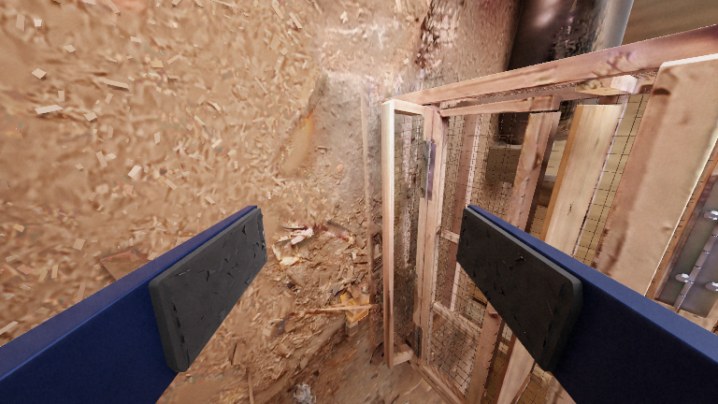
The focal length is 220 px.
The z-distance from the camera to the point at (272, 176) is 38.3 cm.
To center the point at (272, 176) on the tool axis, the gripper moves 15.0 cm to the left and 2.5 cm down.
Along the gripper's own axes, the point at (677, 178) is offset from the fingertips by 21.5 cm to the right, 1.4 cm up and 6.0 cm forward.
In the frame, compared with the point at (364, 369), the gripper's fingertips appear higher.
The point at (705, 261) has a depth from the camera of 19.0 cm.
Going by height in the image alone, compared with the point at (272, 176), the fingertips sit lower.
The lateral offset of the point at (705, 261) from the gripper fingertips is 29.4 cm to the right.
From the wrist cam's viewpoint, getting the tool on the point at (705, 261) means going down.
